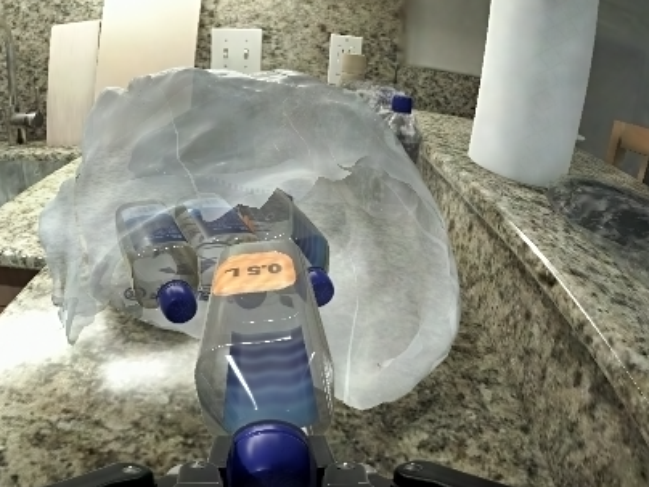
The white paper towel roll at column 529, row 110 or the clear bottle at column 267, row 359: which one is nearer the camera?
The nearer one is the clear bottle.
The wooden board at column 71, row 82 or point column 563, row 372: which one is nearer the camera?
The nearer one is point column 563, row 372.
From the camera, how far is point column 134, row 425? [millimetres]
About 250 mm.
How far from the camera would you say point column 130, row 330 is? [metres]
Roughly 0.339 m from the viewpoint.
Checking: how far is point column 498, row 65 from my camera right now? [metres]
Approximately 0.459 m.
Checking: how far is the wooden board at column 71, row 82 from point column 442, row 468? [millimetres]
~1072 mm
